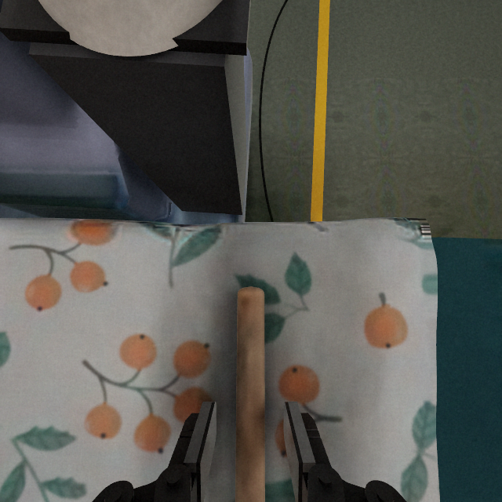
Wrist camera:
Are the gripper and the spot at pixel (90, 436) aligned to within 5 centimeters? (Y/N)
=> N
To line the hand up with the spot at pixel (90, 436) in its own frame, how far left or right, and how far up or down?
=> To line the gripper up with the spot at pixel (90, 436) in its own frame, it should move 9.2 centimeters left and 1.6 centimeters down.
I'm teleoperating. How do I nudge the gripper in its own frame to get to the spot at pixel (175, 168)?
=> Travel 10.5 centimeters left, 19.1 centimeters up and 22.4 centimeters forward.
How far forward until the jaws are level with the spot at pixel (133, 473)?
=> 0.8 centimeters in the pointing direction.
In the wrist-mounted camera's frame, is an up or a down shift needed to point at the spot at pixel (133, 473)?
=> Camera frame says down.
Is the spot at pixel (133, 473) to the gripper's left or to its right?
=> Confirmed: left.
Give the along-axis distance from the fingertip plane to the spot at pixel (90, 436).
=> 1.1 centimeters from the fingertips.
